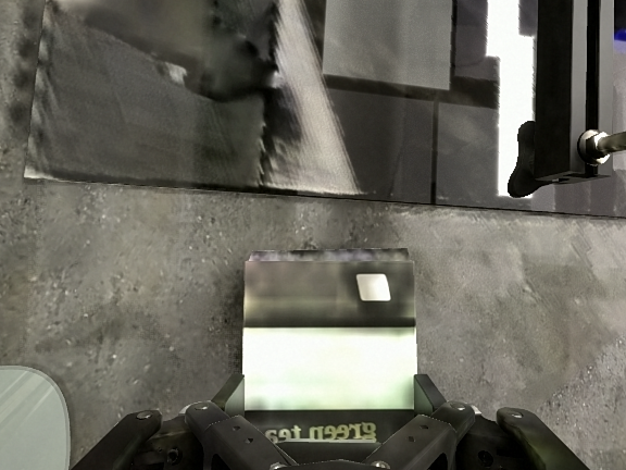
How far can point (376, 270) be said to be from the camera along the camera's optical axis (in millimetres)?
180

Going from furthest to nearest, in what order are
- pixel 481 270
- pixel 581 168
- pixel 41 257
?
pixel 481 270
pixel 41 257
pixel 581 168

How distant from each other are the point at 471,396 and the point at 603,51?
9.92 inches

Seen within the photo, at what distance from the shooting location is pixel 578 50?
168 millimetres

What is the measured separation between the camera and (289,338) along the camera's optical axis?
0.181 meters

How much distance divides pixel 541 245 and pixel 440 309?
0.107 metres

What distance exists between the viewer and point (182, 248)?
0.872 ft

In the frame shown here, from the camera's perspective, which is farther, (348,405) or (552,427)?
(552,427)

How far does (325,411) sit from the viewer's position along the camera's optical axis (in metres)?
0.179

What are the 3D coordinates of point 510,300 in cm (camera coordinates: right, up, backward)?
(16.5, -5.4, -29.3)

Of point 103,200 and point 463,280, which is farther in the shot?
point 463,280

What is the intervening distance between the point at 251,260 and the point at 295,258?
2.2 centimetres

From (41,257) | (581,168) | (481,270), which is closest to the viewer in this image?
(581,168)

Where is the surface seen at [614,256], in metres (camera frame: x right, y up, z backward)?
(0.267, -0.018, -0.305)

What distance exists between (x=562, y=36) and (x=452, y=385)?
0.250 meters

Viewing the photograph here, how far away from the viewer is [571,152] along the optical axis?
16.6 centimetres

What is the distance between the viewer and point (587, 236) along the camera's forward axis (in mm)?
302

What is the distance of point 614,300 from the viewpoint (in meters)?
0.303

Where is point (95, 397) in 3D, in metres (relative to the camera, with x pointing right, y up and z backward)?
(-0.148, -0.110, -0.258)

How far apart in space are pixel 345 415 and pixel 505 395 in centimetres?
18.5

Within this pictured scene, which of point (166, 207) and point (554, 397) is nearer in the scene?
point (166, 207)

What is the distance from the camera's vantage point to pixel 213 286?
268 mm

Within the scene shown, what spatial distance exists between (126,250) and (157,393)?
0.102 meters
